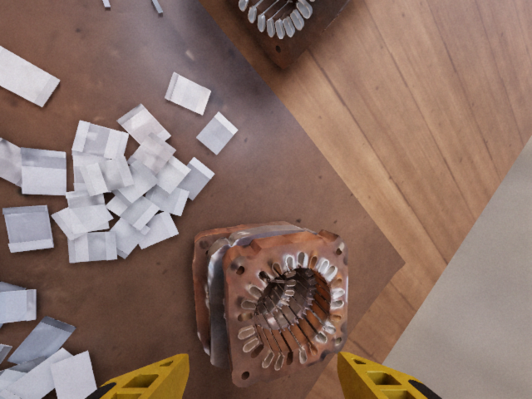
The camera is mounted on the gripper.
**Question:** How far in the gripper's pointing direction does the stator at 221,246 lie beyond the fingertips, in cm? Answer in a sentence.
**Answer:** The forward offset of the stator at 221,246 from the gripper's fingertips along the approach axis is 5.7 centimetres.

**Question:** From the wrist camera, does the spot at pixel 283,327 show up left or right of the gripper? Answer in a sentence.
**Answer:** In this image, the spot at pixel 283,327 sits on the gripper's right.

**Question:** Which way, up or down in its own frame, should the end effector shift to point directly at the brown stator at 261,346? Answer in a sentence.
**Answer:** To aim directly at the brown stator at 261,346, the end effector must shift, in its own frame, down.

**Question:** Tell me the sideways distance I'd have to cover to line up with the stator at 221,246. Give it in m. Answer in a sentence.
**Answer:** Measured left/right from the fingertips, the stator at 221,246 sits 0.037 metres left.

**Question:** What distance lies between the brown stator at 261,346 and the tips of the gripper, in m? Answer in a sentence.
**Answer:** The separation between the fingertips and the brown stator at 261,346 measures 0.054 metres.

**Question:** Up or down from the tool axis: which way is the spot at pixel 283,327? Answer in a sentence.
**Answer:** For pointing at the spot at pixel 283,327, the required vertical shift in the tool frame is down.

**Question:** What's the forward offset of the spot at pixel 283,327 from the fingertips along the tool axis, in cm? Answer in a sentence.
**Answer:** Projected onto the approach axis, the distance from the fingertips to the spot at pixel 283,327 comes to 7.6 centimetres.

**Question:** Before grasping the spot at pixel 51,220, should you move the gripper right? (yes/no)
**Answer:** no

